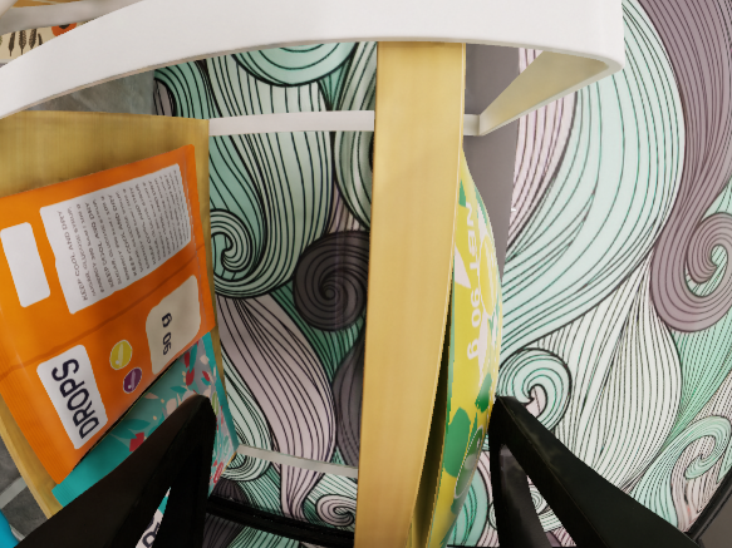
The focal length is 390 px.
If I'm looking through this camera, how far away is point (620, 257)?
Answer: around 38 cm
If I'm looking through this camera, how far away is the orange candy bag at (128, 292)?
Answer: around 16 cm
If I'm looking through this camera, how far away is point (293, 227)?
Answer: around 45 cm
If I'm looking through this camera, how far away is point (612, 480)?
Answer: around 46 cm
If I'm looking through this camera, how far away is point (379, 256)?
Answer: around 5 cm
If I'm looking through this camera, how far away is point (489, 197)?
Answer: around 25 cm
